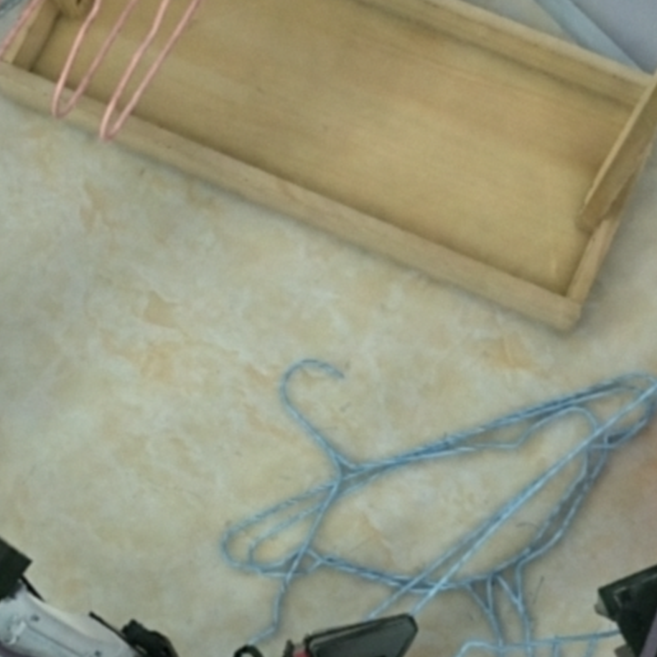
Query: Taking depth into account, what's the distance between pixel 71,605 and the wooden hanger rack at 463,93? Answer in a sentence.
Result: As the crow flies, pixel 71,605 to the wooden hanger rack at 463,93 is 0.59 meters.
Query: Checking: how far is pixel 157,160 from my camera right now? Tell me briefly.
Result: The distance between the lens and pixel 157,160 is 1.27 meters.
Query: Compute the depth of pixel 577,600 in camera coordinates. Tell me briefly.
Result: Looking through the camera, pixel 577,600 is about 1.18 meters away.
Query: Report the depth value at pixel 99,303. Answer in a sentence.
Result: As far as I can tell, pixel 99,303 is 1.24 meters from the camera.
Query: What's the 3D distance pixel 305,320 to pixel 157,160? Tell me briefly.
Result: Straight-line distance, pixel 305,320 to pixel 157,160: 0.21 meters.
